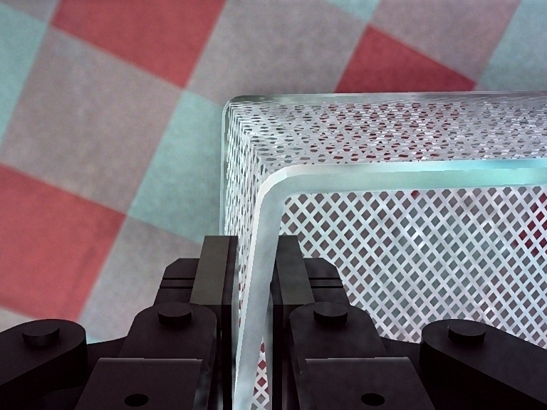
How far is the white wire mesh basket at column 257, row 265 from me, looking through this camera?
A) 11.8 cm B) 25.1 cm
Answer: A)
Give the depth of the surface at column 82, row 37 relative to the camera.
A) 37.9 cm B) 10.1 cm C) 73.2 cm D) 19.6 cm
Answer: D)
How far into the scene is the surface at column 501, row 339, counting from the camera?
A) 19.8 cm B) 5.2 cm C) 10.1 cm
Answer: C)
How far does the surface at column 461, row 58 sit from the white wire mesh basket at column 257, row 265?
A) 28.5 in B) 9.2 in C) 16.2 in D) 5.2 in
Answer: D)
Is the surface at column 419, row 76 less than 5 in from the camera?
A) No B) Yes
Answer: A)
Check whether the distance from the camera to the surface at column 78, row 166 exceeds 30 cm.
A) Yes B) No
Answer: B)
